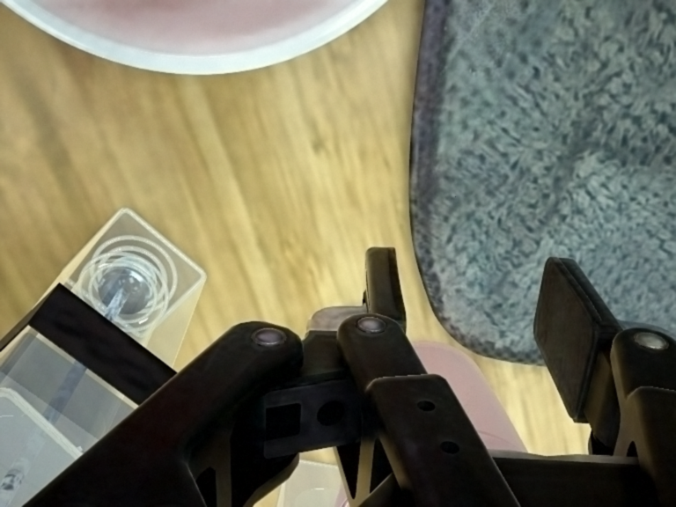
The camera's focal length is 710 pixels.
shallower of point [617, 501] and point [561, 297]	point [617, 501]
camera-to-point [247, 155] distance	26 centimeters
camera-nearest of point [521, 81] and point [243, 377]	point [243, 377]
point [565, 134] range from camera	24 centimeters
viewer distance to point [540, 60]	23 centimeters
